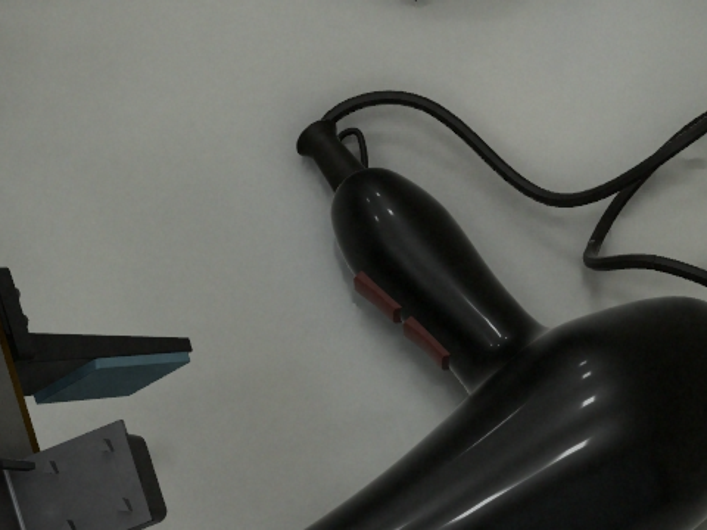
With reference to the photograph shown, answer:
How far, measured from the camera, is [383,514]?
2.490 feet

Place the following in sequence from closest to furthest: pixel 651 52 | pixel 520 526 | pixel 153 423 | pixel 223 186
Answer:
pixel 520 526, pixel 153 423, pixel 223 186, pixel 651 52

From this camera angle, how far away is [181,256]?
862 millimetres

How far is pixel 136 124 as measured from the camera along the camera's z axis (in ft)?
2.918

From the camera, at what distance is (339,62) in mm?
922

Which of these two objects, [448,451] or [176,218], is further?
[176,218]

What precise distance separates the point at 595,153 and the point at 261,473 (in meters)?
0.201

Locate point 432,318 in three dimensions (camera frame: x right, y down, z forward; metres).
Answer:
(0.028, 0.019, 0.826)

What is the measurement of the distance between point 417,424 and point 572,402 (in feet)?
0.303

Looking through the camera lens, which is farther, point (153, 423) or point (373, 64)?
point (373, 64)

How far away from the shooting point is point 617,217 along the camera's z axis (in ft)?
2.977

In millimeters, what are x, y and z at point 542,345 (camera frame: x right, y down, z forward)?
(64, 27, 789)

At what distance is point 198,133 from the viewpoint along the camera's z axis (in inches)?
35.13

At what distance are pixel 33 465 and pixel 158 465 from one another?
221mm

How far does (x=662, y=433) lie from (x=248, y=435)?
15.3 centimetres

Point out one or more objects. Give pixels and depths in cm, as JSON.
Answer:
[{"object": "black hair dryer power cord", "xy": [682, 140], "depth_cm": 84.8}]

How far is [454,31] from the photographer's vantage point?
3.087ft

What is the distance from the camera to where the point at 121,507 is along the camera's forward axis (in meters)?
0.585
